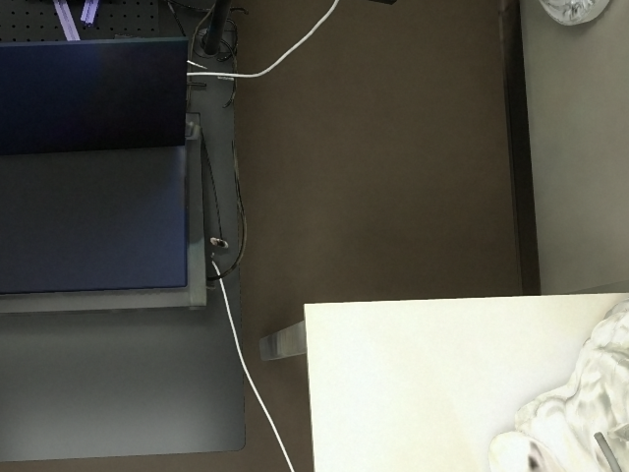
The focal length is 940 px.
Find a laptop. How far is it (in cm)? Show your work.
Position in the image: (97, 198)
Endpoints: (59, 41), (69, 292)
Span in the image = sqrt((69 - 59)^2 + (292 - 41)^2) = 251 px
True span ≈ 43.3 cm
Depth = focal length * true span / span in the image = 940 * 43.3 / 251 = 162.2 cm
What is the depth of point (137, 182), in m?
1.69
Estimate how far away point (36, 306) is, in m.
1.68
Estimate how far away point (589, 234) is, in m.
2.33
